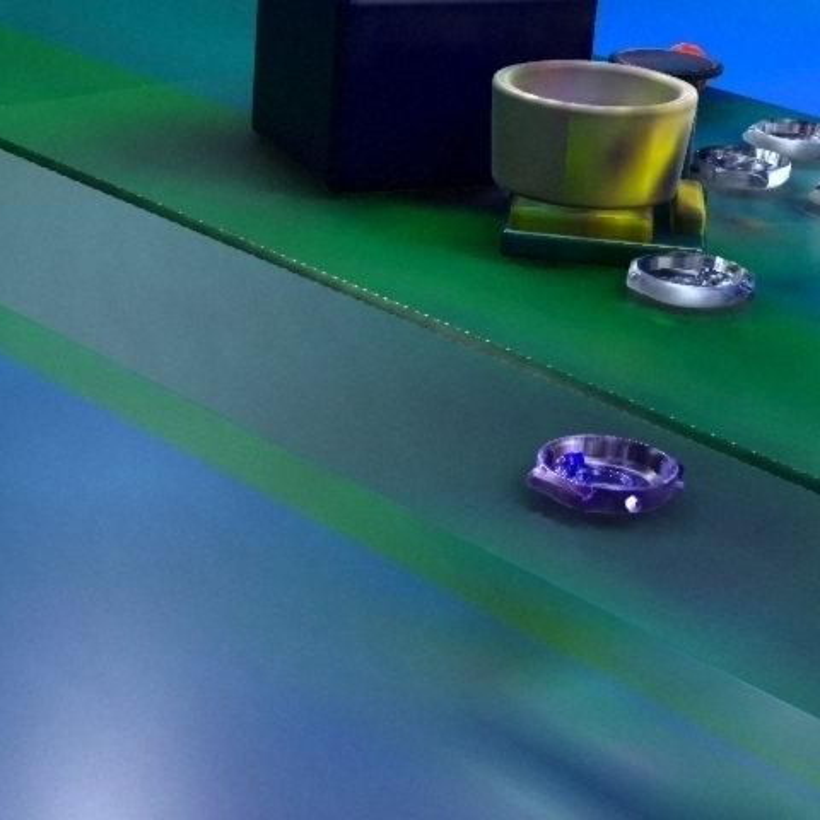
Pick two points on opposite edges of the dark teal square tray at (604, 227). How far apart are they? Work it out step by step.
True span ≈ 8.4 cm
Edges: (500, 236), (705, 219)
Apparent span = sqrt((705 - 500)^2 + (236 - 219)^2) = 206 px
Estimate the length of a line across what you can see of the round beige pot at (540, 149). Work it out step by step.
True span ≈ 8.0 cm
Edges: (492, 127), (688, 142)
Apparent span = sqrt((688 - 492)^2 + (142 - 127)^2) = 197 px
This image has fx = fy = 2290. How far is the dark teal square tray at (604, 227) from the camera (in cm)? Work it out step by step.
Depth = focal length * true span / apparent span = 2290 * 8.4 / 206 = 93.4 cm
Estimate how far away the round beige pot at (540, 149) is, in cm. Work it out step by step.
Depth = focal length * true span / apparent span = 2290 * 8.0 / 197 = 93.0 cm
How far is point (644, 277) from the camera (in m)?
0.894
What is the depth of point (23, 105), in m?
1.128
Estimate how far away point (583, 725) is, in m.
0.581
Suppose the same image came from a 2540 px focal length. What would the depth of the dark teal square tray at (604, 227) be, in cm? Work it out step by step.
Depth = focal length * true span / apparent span = 2540 * 8.4 / 206 = 103.6 cm
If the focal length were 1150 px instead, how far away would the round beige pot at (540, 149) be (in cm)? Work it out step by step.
Depth = focal length * true span / apparent span = 1150 * 8.0 / 197 = 46.7 cm
